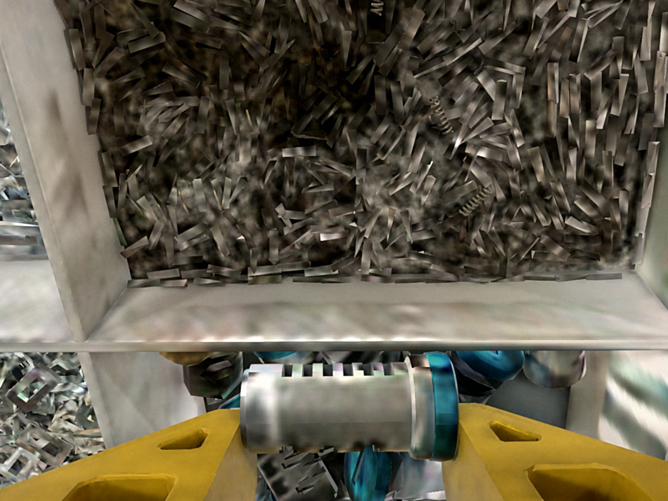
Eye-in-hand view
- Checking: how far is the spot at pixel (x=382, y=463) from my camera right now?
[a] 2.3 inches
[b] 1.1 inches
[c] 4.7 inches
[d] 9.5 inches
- c
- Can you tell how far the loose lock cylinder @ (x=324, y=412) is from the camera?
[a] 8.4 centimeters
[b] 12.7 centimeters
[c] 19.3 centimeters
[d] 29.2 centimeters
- a
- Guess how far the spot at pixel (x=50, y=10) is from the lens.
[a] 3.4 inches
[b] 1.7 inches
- a
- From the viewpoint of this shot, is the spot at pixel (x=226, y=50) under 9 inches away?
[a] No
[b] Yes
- b
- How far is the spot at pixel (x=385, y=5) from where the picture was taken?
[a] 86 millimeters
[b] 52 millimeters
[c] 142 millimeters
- a
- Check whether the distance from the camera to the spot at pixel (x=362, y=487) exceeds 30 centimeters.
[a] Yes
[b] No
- b
